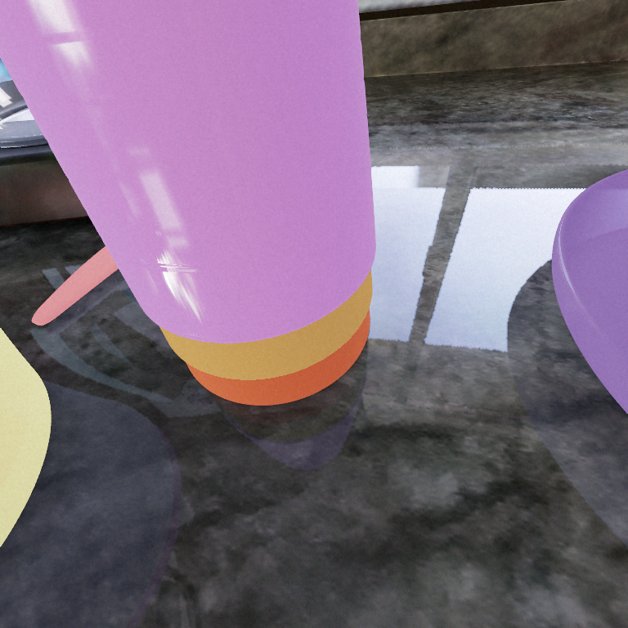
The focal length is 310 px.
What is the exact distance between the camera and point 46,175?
7.05 inches

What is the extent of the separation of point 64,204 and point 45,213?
1.5 cm

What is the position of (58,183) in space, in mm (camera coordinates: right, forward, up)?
(-151, 182, 77)

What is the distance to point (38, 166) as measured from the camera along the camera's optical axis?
17.6cm

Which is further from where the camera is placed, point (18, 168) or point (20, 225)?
point (20, 225)

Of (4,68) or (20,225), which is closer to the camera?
(4,68)

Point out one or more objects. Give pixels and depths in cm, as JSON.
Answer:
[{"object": "red utensil", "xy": [81, 279], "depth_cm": 14.8}]

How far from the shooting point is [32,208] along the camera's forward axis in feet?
0.620

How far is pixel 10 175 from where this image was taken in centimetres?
17.8

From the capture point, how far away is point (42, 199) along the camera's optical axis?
18.6 centimetres

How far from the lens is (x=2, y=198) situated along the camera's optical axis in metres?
0.185

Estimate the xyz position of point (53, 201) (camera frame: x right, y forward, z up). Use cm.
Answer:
(-15.9, 18.8, 6.9)

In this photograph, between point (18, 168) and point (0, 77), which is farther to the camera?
point (18, 168)

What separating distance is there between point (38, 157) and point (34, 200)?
27 mm

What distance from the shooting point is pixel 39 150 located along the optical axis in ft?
0.586

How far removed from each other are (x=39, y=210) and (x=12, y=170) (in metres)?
0.023

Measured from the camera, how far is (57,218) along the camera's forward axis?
0.635 ft

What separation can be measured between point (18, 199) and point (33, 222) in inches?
0.56
